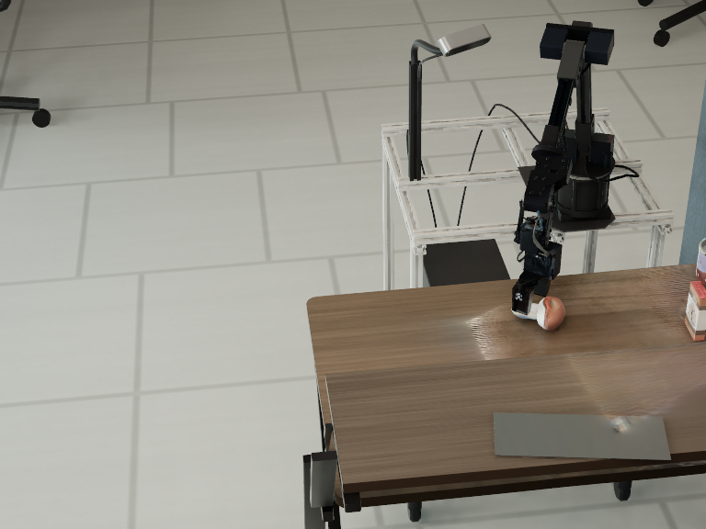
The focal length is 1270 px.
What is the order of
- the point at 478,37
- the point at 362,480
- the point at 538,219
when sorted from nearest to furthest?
the point at 362,480 → the point at 538,219 → the point at 478,37

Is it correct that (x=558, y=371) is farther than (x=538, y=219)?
No

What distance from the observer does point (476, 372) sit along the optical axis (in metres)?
1.59

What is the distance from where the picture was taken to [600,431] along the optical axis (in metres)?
1.49

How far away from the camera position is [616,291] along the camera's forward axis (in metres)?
1.97

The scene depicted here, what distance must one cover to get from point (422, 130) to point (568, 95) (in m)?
0.64

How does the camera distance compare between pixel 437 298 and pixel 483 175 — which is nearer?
pixel 437 298

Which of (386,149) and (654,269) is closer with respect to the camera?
(654,269)

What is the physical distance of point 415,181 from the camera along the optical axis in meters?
2.28

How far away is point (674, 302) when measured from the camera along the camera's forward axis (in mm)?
1941

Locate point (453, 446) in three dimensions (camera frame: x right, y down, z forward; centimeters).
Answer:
(11.7, 21.3, 147.6)

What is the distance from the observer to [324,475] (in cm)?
152.3

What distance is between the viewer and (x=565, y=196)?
2.13m

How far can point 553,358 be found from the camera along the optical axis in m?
1.61

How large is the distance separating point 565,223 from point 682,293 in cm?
26.4

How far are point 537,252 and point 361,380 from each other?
0.38 m

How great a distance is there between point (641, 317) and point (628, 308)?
0.03 m

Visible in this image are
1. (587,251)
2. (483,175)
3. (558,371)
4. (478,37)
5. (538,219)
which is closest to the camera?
(558,371)

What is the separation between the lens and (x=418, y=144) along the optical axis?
7.344 feet

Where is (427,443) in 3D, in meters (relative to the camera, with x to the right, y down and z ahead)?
(0.087, 0.209, 1.482)

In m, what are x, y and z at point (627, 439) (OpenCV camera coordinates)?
(0.319, 0.204, 1.476)

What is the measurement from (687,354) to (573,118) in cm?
97.0

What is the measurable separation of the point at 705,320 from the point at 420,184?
639 mm
